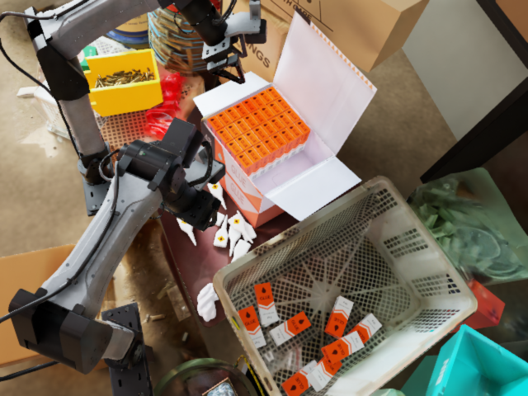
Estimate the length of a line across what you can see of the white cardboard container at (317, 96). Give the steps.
Actual size ≈ 36.2 cm
Opposite edges: (232, 179), (356, 67)
Apparent size = √((356 - 232)² + (179 - 67)²) = 167 px
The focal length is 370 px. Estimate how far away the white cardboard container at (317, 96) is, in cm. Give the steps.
Depth = focal length · actual size / apparent size = 370 · 36.2 / 167 = 80.2 cm
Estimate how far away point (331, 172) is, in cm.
83.9
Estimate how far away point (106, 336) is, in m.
0.494
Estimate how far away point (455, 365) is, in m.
0.867
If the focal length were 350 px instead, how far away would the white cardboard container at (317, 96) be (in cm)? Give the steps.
Depth = focal length · actual size / apparent size = 350 · 36.2 / 167 = 75.9 cm
